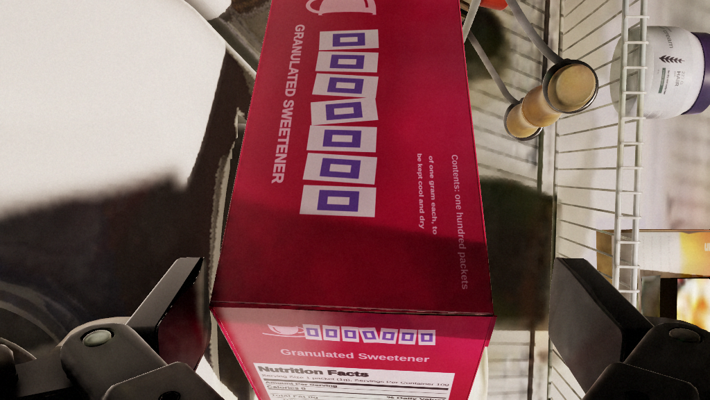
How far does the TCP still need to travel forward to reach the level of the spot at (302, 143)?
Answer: The spot at (302, 143) lies ahead of the gripper tips, along the gripper axis, by 1.8 cm.
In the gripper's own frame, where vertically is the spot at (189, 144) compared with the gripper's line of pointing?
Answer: The vertical component of the spot at (189, 144)'s offset from the gripper axis, in the wrist image, is 3.2 cm up.
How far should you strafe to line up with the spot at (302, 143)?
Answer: Taken left-right from the claw, the spot at (302, 143) is located 2.1 cm to the left.
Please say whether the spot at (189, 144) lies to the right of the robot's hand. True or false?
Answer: false
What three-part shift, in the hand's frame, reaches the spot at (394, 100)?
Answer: Relative to the jaws and in their own frame, the spot at (394, 100) is 0.5 cm to the right, 4.3 cm up and 3.0 cm forward.
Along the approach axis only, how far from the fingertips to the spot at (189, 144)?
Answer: Depth-wise, along the approach, the spot at (189, 144) lies in front of the fingers by 1.7 cm.
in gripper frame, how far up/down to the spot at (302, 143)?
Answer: The TCP, moving up or down in the gripper frame to center on the spot at (302, 143), needs to go 3.2 cm up.
